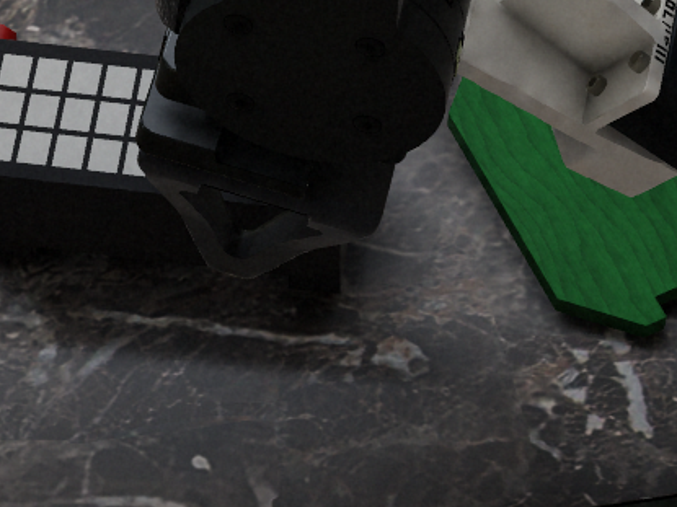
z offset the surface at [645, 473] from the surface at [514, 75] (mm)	134
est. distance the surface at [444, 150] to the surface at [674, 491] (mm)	135
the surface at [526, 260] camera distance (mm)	823
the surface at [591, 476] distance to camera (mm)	789
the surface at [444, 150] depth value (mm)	843
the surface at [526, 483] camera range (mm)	788
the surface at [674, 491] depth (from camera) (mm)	786
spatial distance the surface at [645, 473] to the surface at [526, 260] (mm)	79
